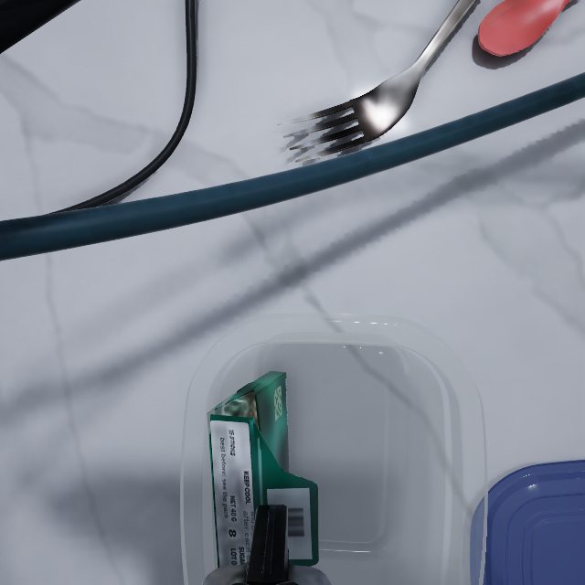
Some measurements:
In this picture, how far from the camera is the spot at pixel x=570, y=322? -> approx. 20.9 cm
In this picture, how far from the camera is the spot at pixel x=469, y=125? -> approx. 14.7 cm
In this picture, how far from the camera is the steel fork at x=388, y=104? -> approx. 20.6 cm
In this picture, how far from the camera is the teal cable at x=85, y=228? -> approx. 9.8 cm
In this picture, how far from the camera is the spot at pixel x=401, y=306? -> approx. 21.7 cm
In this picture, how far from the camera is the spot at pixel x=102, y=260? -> approx. 23.1 cm
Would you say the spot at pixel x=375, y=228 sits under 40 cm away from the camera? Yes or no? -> yes
